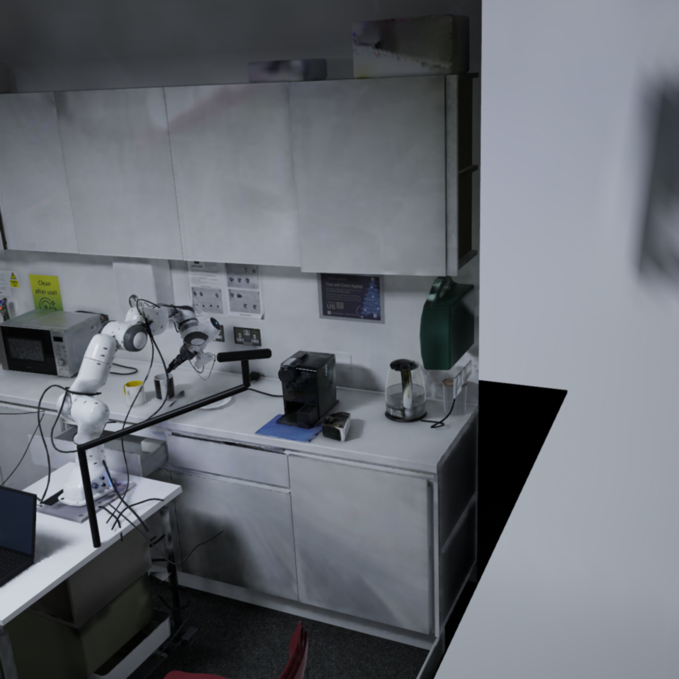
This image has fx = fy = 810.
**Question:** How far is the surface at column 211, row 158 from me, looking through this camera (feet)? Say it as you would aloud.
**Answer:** eleven feet

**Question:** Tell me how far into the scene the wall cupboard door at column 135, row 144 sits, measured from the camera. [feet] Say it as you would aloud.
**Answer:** eleven feet

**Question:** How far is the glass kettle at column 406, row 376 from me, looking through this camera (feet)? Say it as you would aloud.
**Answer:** eleven feet

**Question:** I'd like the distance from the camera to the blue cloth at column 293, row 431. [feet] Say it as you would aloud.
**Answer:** eleven feet

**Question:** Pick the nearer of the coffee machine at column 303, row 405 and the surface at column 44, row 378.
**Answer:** the coffee machine at column 303, row 405

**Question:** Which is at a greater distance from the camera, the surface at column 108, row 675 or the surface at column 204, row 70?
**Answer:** the surface at column 204, row 70

